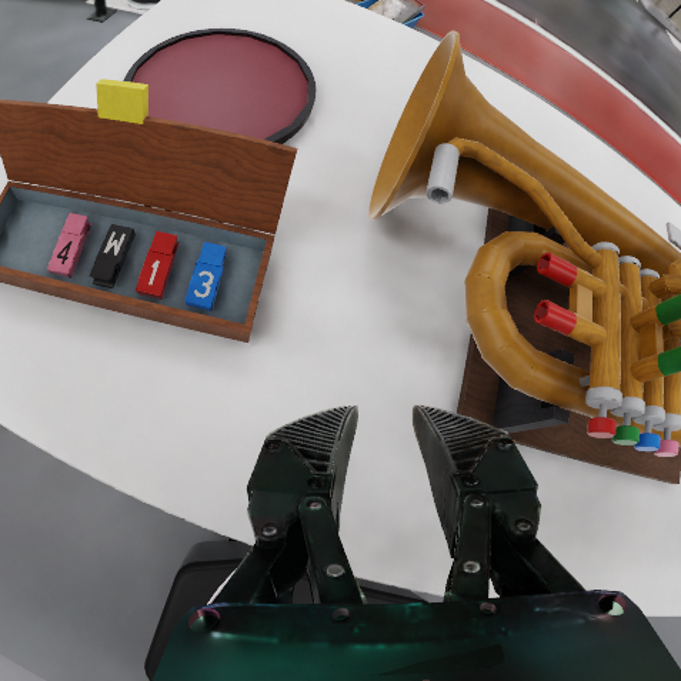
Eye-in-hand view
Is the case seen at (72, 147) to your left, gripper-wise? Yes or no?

yes

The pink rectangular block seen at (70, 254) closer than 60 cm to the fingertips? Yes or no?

yes

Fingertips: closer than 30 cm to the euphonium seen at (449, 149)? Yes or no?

yes

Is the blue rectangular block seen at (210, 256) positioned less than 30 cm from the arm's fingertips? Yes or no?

yes

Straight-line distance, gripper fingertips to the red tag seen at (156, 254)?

Around 20.6 cm, I'd say.

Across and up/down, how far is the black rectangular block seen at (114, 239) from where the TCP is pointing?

Move the gripper 19.3 cm left and 8.1 cm up.

